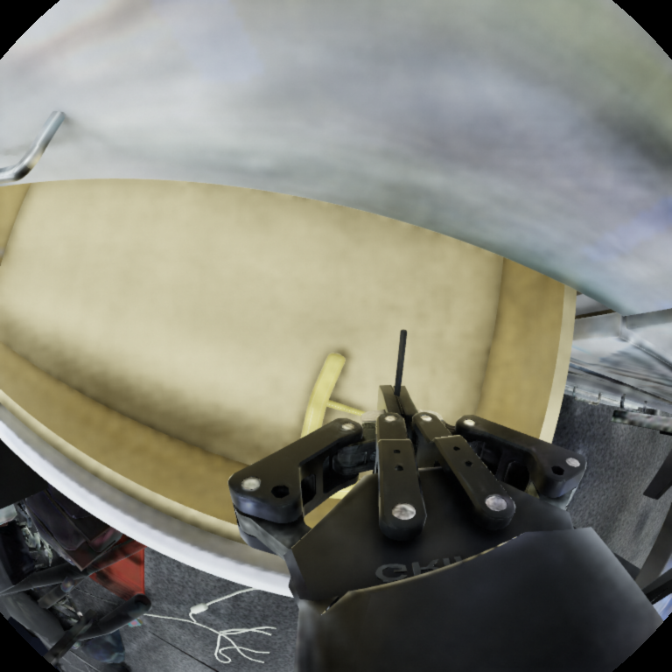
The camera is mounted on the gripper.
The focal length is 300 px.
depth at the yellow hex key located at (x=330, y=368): 23.2 cm
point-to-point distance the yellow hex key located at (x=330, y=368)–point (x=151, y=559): 117.4 cm
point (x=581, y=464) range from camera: 7.5 cm
